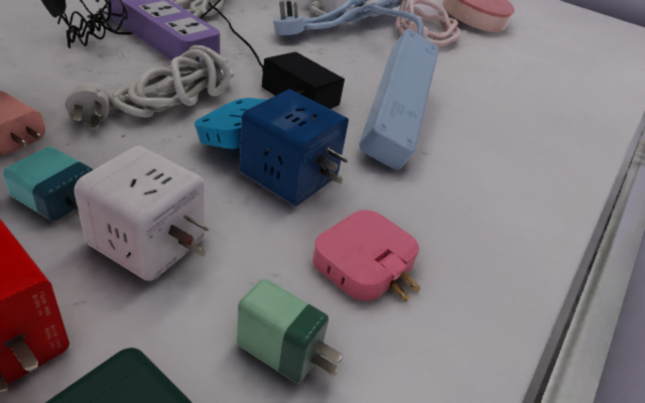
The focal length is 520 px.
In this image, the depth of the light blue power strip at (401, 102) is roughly 47.2 centimeters.
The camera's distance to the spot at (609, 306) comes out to 39.1 centimeters.
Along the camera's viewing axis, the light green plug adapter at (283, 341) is 27.5 centimeters out.
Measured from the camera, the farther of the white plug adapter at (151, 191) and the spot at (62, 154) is the spot at (62, 154).
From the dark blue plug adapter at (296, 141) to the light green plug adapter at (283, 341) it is 15.1 centimeters.
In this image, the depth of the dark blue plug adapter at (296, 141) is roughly 37.1 centimeters.
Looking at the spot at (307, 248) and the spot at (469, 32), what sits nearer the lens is the spot at (307, 248).
